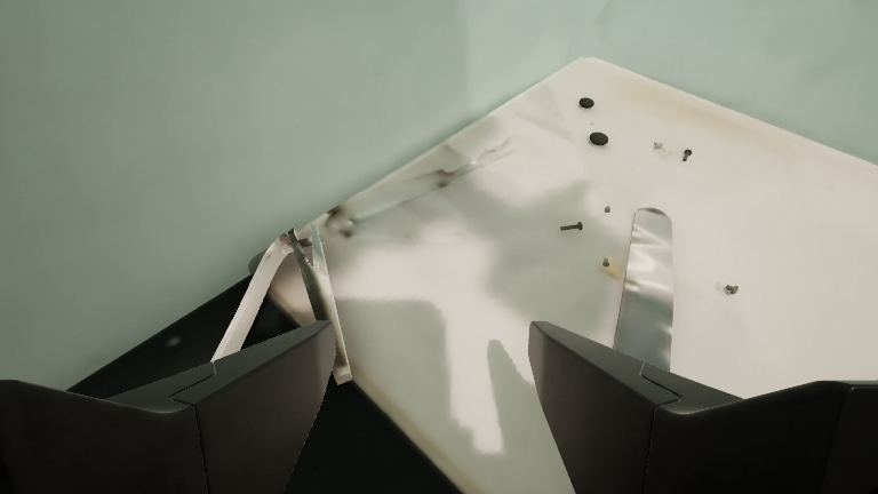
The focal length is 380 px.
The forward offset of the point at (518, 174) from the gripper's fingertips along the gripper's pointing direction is twelve centimetres.
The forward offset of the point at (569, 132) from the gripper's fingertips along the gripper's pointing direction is fifteen centimetres.
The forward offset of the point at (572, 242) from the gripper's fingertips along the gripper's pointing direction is eight centimetres.
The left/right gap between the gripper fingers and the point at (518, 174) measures four centimetres to the right.
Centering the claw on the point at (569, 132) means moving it eight centimetres to the right and six centimetres up.
